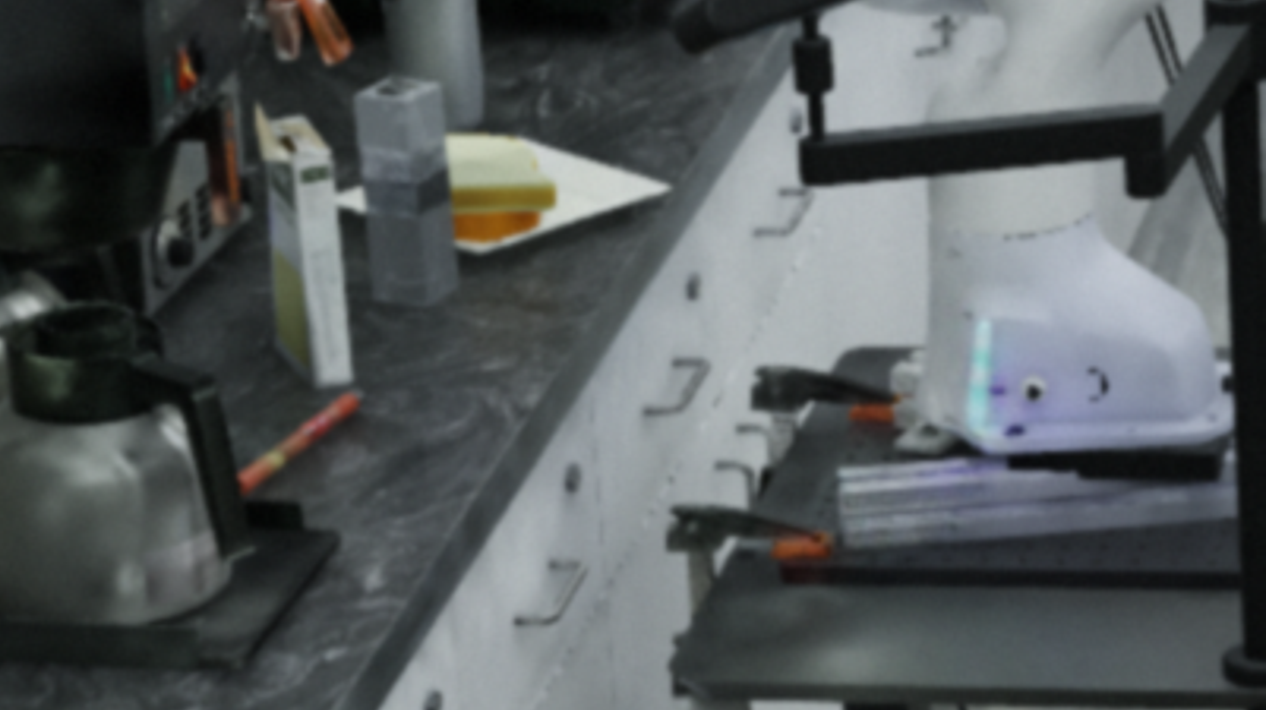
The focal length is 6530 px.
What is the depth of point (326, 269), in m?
4.409
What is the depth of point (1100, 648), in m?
4.200
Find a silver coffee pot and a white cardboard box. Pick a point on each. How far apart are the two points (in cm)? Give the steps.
Silver coffee pot: at (58, 509), depth ≈ 398.6 cm
White cardboard box: at (298, 272), depth ≈ 442.3 cm
Gap in the image plane ≈ 20.9 cm
Depth gap = 442.3 - 398.6 = 43.7 cm
Total distance = √(gap in the image plane² + depth gap²) = √(20.9² + 43.7²) = 48.4 cm
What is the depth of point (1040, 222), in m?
4.325
